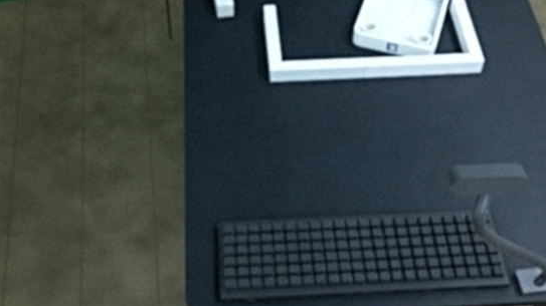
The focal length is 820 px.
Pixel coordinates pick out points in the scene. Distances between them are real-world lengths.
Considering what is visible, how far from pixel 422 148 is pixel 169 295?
2.942 ft

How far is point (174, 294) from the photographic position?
2.032 meters

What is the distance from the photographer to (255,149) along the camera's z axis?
1.381m

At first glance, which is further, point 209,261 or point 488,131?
point 488,131

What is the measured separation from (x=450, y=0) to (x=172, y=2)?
1293 mm

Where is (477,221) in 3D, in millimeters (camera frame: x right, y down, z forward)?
(240, 80, 962)

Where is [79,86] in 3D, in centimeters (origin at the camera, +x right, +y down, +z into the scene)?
(-58.2, -20.0, 246.2)

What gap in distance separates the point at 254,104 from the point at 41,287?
0.909 metres

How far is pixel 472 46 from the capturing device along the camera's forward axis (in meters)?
1.502

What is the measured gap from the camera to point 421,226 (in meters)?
1.271

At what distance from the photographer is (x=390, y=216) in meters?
1.285

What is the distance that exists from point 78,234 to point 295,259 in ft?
3.486

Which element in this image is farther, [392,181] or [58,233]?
[58,233]

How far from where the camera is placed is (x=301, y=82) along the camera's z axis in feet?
4.855

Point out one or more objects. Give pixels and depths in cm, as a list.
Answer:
- keyboard (348, 270): 121.4 cm
- white rectangular slab (401, 15): 158.5 cm

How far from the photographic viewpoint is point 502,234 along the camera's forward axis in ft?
4.211

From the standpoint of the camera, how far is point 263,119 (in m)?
1.423

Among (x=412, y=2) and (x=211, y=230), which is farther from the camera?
(x=412, y=2)
